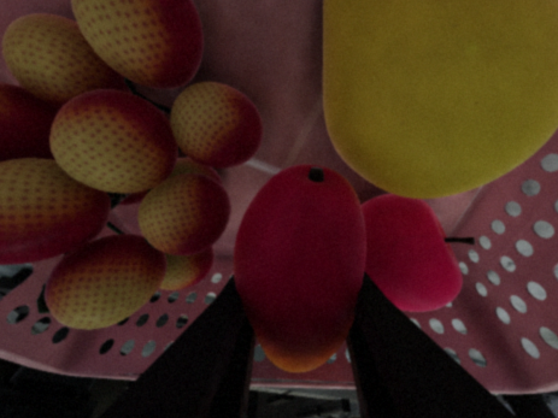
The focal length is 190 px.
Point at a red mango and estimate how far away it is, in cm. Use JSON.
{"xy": [304, 233], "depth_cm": 4.7}
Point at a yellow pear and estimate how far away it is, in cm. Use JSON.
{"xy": [457, 53], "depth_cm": 4.0}
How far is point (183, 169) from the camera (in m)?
0.101
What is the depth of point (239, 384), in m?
0.070
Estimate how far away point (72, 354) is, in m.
0.123
